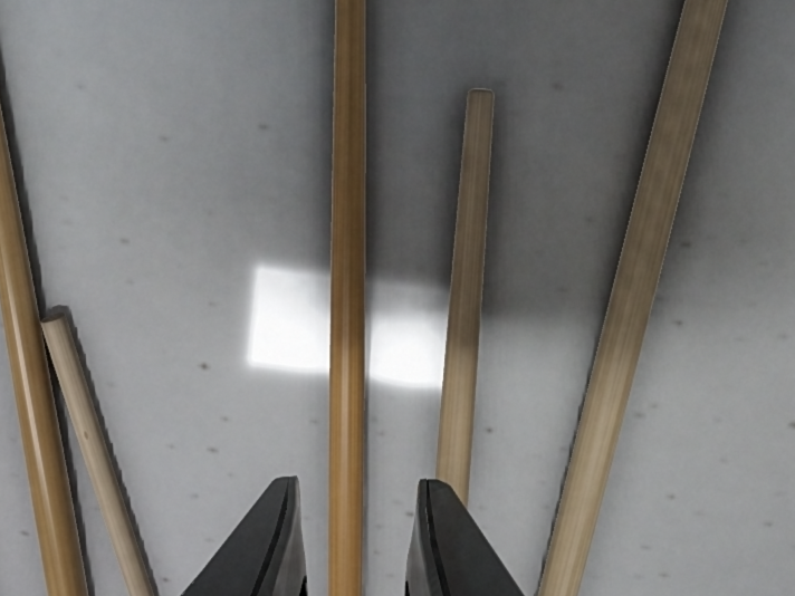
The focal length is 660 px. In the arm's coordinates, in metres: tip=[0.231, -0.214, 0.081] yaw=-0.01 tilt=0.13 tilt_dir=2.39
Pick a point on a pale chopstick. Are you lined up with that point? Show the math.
Pale chopstick: pixel (463, 340)
Spot straight below the gripper: (378, 372)
Offset right in the image: about 0.016 m
Offset up in the image: about 0.011 m
Image right, in the arm's axes = (cos(yaw), sin(yaw)) = (cos(-0.01), sin(-0.01)) = (1.000, -0.010)
Image up, in the arm's axes = (-sin(yaw), cos(yaw)) = (0.010, 1.000)
Move = offset right * image right + offset up * image up = 0.016 * (1.000, -0.010) + 0.011 * (0.010, 1.000) = (0.016, 0.011) m
Target = tip + move = (0.231, -0.214) + (0.016, 0.011) = (0.247, -0.203) m
Distance to move = sqrt(0.016^2 + 0.011^2) = 0.019 m
Lined up (within 0.02 m)? 0.019 < 0.02, so yes
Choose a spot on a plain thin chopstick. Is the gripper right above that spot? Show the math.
Plain thin chopstick: pixel (139, 586)
Spot straight below the gripper: (378, 372)
Offset right in the image: about -0.051 m
Offset up in the image: about -0.053 m
Image right, in the arm's axes = (cos(yaw), sin(yaw)) = (cos(-0.01), sin(-0.01)) = (1.000, -0.010)
Image up, in the arm's axes = (-sin(yaw), cos(yaw)) = (0.010, 1.000)
Move = offset right * image right + offset up * image up = -0.051 * (1.000, -0.010) + (-0.053) * (0.010, 1.000) = (-0.052, -0.052) m
Target = tip + move = (0.231, -0.214) + (-0.052, -0.052) = (0.179, -0.266) m
Distance to move = sqrt((-0.052)^2 + (-0.052)^2) = 0.074 m
Lined up (within 0.02 m)? 0.074 >= 0.02, so no
